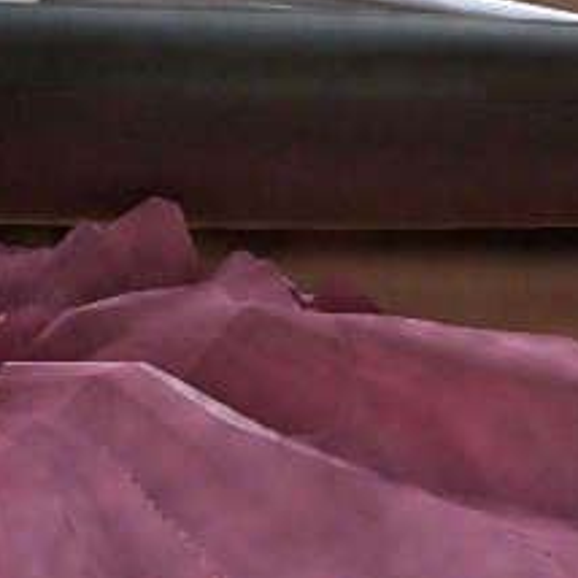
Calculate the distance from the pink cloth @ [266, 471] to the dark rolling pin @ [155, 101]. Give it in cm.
6.0
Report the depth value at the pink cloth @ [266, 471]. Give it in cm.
58.3
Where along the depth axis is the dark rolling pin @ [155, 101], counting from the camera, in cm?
61.6
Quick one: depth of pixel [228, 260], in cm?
61.5
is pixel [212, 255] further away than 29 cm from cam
Yep.
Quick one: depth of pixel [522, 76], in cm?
61.6
